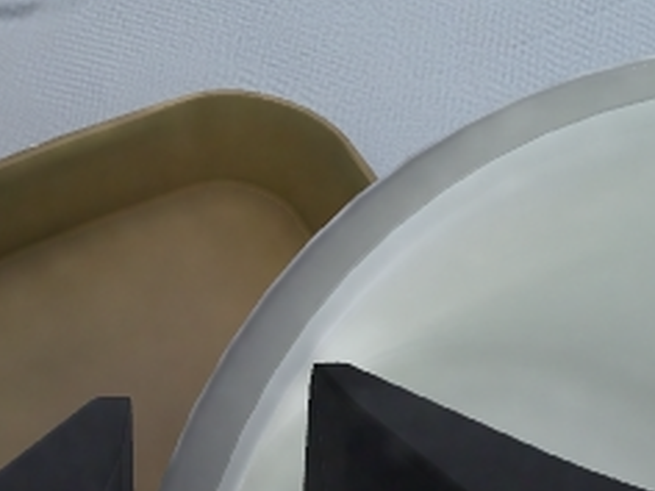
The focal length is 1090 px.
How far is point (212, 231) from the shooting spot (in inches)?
10.56

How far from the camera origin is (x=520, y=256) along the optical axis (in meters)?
0.104

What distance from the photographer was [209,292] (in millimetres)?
264

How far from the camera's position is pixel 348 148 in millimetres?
236

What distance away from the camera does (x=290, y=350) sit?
0.065 m

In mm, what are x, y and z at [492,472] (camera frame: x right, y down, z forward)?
(7, 10, 47)

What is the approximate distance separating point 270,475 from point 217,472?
0.260ft

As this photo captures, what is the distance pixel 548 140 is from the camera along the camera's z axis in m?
0.071

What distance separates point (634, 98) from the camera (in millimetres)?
72

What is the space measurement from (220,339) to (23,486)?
209 millimetres

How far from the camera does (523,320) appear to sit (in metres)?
0.134

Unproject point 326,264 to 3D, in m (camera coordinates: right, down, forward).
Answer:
(0.000, 0.001, 0.066)

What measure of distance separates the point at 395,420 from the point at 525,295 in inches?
2.61

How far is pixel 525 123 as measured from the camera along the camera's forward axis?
7.0cm

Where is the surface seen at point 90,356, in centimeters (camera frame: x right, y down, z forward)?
(-5.7, 2.7, 25.6)
